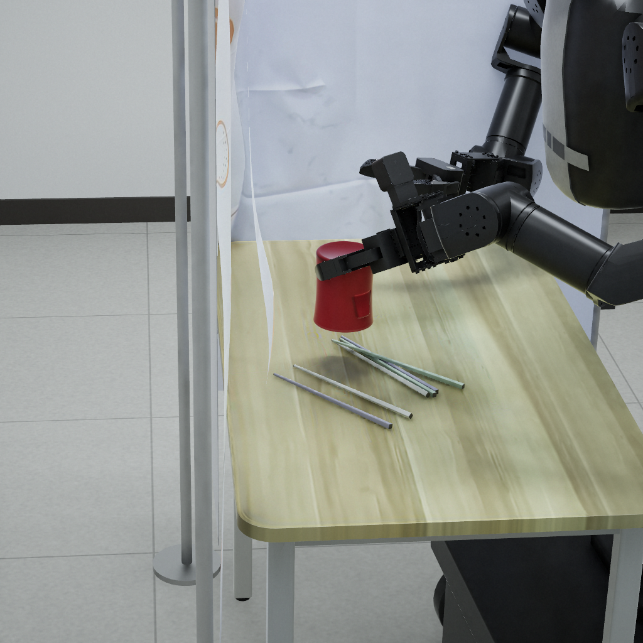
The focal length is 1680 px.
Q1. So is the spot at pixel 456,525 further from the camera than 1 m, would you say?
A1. Yes.

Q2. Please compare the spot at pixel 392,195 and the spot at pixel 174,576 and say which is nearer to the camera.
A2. spot at pixel 392,195

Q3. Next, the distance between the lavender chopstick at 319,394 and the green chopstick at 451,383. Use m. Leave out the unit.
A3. 0.21

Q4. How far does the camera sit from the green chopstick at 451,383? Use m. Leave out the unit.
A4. 2.58

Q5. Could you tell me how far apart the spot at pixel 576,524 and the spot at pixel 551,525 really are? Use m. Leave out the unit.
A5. 0.03

